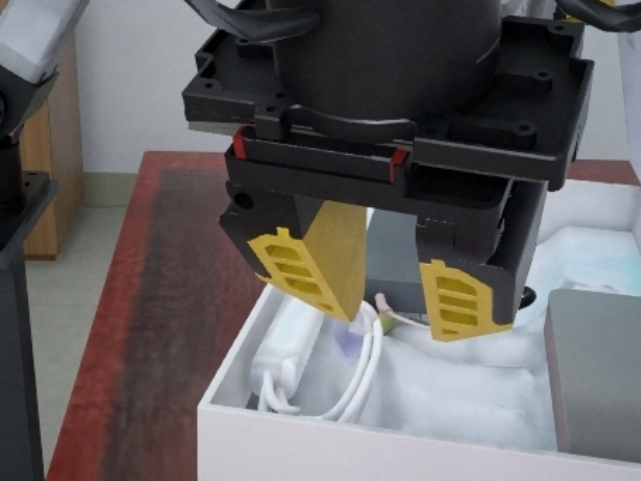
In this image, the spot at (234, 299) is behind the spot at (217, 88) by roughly 19.2 inches.
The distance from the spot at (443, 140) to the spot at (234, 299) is 20.7 inches.
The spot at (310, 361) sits 17.7 inches from the camera.
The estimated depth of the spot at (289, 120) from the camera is 8.7 inches.
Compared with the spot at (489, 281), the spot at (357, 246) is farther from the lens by 2.3 inches.
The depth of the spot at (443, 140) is 8.0 inches.
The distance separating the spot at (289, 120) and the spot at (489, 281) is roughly 2.6 inches.
